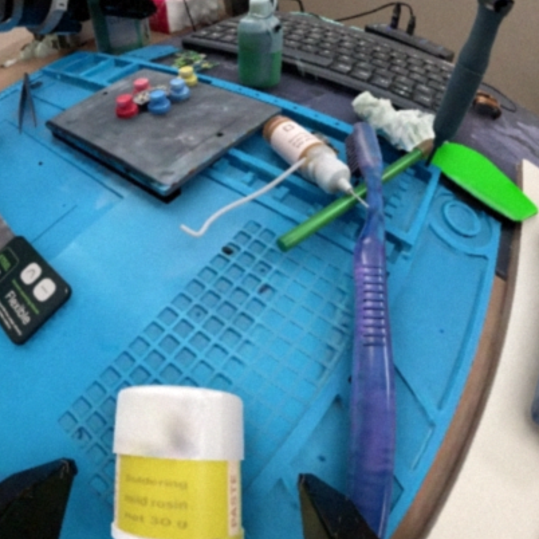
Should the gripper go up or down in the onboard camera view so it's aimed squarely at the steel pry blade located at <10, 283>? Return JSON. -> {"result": "up"}
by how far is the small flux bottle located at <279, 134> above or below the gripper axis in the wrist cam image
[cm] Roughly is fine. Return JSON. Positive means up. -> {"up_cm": 10}
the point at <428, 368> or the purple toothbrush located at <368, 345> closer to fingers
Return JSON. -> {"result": "purple toothbrush located at <368, 345>"}
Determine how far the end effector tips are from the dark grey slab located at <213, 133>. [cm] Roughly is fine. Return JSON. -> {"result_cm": 16}
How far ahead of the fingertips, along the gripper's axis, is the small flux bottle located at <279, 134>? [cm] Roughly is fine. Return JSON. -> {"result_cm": 11}
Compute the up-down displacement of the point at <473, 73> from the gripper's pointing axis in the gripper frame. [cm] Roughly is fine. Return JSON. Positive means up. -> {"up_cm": 13}
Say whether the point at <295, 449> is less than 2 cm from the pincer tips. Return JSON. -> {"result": false}
